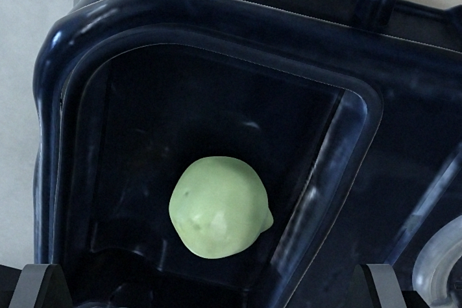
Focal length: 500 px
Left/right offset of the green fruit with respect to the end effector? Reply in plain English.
Probably 0.6cm to the right.
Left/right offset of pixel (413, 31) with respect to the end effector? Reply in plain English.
Probably 6.2cm to the right.
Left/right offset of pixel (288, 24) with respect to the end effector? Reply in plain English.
Probably 2.2cm to the right.
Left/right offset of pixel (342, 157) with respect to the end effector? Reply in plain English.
Probably 4.1cm to the right.
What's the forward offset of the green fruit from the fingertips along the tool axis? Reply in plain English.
Approximately 4.2cm.
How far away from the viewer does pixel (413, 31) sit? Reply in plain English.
Maybe 15.1cm.
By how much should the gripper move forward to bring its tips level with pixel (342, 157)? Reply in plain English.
That'd be 4.7cm.
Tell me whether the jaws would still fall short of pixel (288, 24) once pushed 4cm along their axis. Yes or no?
Yes.
